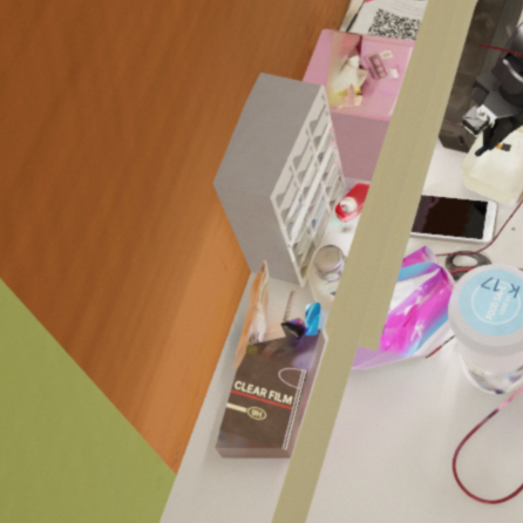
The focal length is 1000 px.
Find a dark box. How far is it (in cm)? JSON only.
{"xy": [277, 371], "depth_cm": 124.4}
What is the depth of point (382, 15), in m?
1.584
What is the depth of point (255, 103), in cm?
123.6
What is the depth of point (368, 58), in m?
1.329
